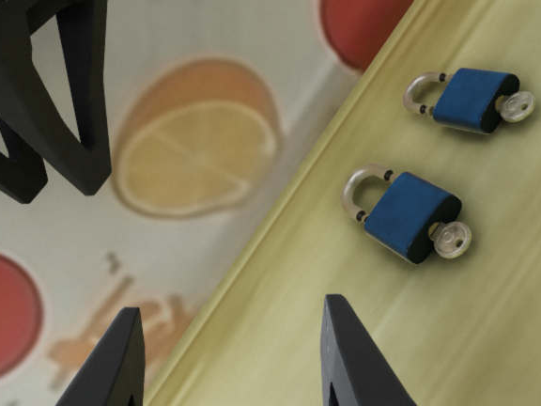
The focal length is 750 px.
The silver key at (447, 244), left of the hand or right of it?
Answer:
Confirmed: right.
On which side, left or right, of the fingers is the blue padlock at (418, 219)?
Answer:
The blue padlock at (418, 219)? right.
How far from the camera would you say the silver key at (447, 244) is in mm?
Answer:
310 millimeters from the camera.
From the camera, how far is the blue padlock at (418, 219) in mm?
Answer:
319 millimeters from the camera.
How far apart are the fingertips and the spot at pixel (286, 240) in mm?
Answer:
My estimate: 264 millimeters.
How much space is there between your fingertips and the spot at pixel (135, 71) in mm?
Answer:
Approximately 234 millimeters.
